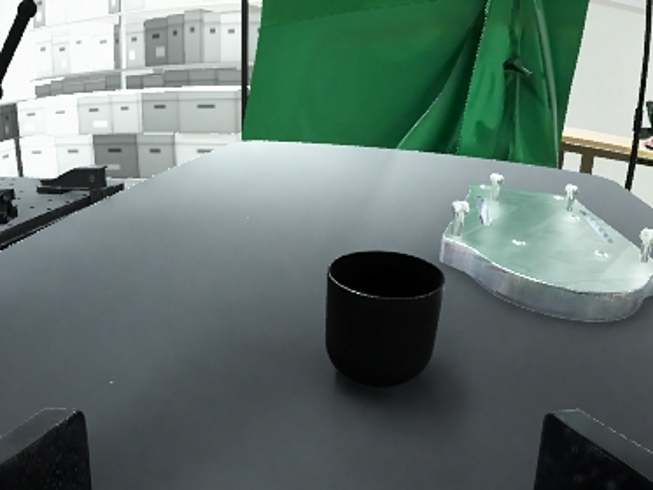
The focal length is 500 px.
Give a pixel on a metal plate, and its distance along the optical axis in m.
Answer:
(550, 231), 0.400 m

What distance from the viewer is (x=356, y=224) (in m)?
0.46

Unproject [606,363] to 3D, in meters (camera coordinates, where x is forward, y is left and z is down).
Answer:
(0.249, -0.160, 0.064)

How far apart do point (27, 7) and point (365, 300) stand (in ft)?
1.91

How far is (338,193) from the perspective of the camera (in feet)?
1.84

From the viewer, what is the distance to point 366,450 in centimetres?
18.7

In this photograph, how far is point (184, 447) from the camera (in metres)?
0.18

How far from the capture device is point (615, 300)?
0.29m

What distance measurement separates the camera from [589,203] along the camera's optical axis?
0.59 metres

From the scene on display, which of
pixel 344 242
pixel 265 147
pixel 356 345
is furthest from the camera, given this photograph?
pixel 265 147

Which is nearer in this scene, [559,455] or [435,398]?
[559,455]

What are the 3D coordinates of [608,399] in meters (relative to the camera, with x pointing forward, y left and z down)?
(0.217, -0.144, 0.075)

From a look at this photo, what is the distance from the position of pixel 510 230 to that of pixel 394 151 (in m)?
0.48

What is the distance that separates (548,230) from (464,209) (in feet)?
0.32

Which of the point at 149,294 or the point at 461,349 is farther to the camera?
the point at 149,294

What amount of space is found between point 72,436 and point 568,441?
0.278 ft

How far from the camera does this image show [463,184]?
63.6 centimetres

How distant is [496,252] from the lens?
0.34 metres
